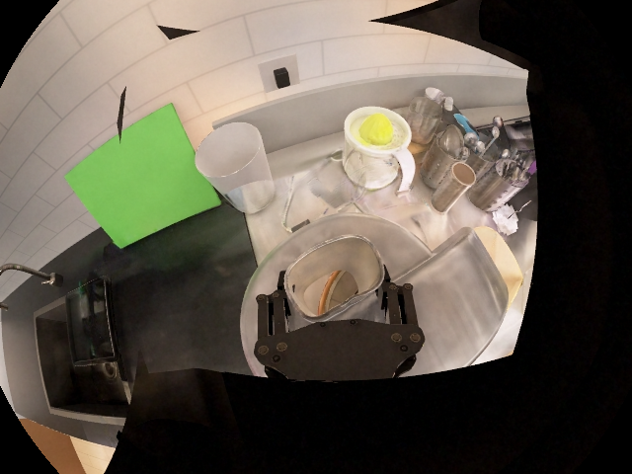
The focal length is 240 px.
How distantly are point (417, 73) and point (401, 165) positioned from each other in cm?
35.1

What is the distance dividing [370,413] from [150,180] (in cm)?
65.8

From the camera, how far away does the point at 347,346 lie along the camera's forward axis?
0.112 meters

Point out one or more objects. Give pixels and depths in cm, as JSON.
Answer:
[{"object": "translucent container", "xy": [236, 174], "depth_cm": 42.4}, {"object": "black tray", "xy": [88, 318], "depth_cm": 51.6}, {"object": "metal canister", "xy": [446, 195], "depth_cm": 50.1}, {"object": "perforated steel utensil holder", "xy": [486, 197], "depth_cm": 51.5}, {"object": "green cutting board", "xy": [134, 174], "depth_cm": 46.9}]

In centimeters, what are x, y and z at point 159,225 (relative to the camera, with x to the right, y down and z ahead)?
(-44.9, -3.3, 59.0)

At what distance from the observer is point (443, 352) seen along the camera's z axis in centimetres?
16.1

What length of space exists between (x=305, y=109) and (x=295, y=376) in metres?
0.600

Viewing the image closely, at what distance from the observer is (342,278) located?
30.1 cm

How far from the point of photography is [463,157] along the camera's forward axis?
0.469 meters

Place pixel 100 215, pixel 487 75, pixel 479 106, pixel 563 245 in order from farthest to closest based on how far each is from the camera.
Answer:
pixel 479 106, pixel 487 75, pixel 100 215, pixel 563 245

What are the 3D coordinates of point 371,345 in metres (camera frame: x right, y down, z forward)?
(0.028, 0.055, 0.111)

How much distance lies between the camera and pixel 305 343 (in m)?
0.116

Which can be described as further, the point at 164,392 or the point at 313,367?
the point at 313,367

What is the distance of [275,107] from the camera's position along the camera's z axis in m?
0.517

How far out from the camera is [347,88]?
52.5cm

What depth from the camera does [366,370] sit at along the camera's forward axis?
99 millimetres

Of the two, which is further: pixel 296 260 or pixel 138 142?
pixel 138 142

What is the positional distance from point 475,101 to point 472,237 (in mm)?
828
